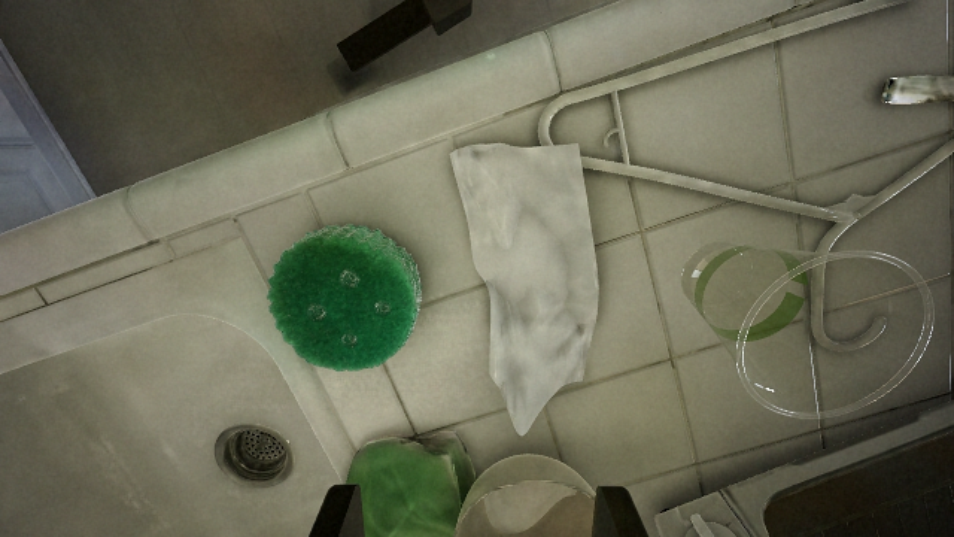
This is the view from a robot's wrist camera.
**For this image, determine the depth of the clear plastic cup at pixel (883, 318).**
23.4 cm

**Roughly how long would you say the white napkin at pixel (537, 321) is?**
18.8 cm

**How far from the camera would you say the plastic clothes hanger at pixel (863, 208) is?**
30.4 cm

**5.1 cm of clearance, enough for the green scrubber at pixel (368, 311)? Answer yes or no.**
No

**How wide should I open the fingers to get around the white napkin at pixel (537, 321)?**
8.0 cm

